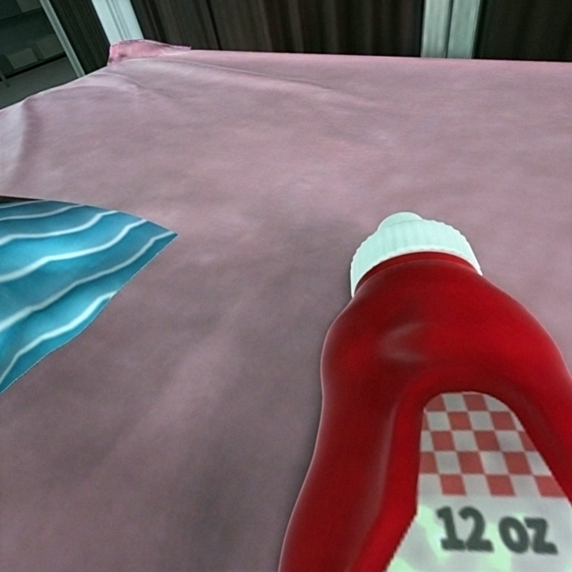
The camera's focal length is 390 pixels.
How far from the camera would you say the surface at [558, 81] is (centimeters)? Answer in a sentence.
=> The camera is 26.7 centimetres from the surface at [558, 81].
How far from the camera would you say the surface at [366, 393] is (centimeters)? Answer in a sentence.
=> The camera is 8.4 centimetres from the surface at [366, 393].
How far from the camera would you say the surface at [562, 2] is (centimeters)? Answer in a sentence.
=> The camera is 30.4 centimetres from the surface at [562, 2].
How far from the camera would you say the surface at [220, 95] is (centimeters)? Answer in a sentence.
=> The camera is 37.2 centimetres from the surface at [220, 95].
How far from the camera would you say the surface at [195, 569] is (centimeters)? Answer in a sentence.
=> The camera is 10.0 centimetres from the surface at [195, 569].
